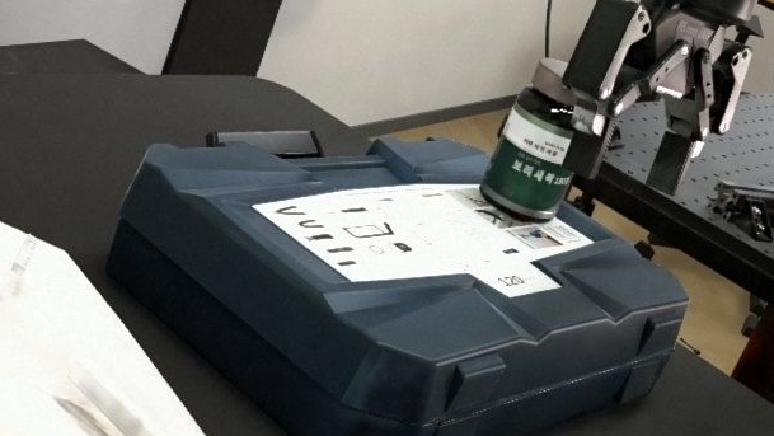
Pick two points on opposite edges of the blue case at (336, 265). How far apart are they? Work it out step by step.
Physical size ≈ 34.6 cm
Edges: (148, 148), (580, 418)
Apparent size = √((580 − 148)² + (418 − 148)²) = 509 px
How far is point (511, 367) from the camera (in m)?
0.86
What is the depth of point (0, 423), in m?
0.41
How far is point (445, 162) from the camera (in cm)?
111.2
